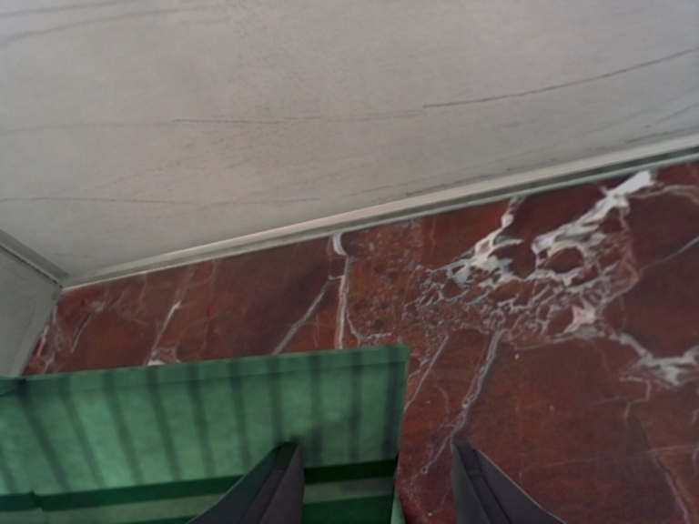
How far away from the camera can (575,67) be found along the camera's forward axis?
49.5cm

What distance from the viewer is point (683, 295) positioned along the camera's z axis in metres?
0.432

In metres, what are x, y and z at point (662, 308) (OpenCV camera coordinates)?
(0.184, 0.028, 0.435)

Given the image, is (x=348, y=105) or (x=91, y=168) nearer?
(x=348, y=105)

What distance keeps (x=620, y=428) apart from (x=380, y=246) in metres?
0.250

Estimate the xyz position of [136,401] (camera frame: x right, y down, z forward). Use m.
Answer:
(-0.037, 0.024, 0.127)

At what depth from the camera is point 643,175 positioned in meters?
0.494

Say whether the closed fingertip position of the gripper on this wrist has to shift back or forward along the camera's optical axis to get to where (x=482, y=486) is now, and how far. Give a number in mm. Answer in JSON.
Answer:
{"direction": "back", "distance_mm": 24}

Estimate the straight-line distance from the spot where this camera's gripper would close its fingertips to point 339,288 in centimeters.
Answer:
46.1

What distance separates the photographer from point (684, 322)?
0.422 metres

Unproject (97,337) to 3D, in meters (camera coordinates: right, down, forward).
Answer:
(-0.261, 0.078, 0.764)

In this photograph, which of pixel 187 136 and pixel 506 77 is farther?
pixel 187 136

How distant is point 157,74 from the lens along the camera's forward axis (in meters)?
0.584

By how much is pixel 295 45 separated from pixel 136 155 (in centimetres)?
22.9

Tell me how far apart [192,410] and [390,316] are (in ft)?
1.395

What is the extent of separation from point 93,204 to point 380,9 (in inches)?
16.56

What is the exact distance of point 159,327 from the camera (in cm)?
71.1

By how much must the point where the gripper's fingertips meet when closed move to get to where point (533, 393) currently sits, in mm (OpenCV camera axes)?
(107, 47, 312)

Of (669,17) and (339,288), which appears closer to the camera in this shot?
(669,17)

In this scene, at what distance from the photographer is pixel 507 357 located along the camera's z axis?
1.559 feet

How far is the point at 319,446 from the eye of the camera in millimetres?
144

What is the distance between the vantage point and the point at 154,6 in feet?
1.724

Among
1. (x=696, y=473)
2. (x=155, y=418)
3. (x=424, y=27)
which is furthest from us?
(x=424, y=27)

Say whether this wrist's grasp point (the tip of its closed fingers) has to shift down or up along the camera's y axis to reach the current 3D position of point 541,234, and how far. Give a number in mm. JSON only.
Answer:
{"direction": "up", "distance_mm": 53}

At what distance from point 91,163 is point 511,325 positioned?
441mm

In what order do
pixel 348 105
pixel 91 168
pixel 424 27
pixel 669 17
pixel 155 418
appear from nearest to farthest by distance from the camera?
pixel 155 418 → pixel 669 17 → pixel 424 27 → pixel 348 105 → pixel 91 168

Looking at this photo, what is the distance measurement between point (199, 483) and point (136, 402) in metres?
0.029
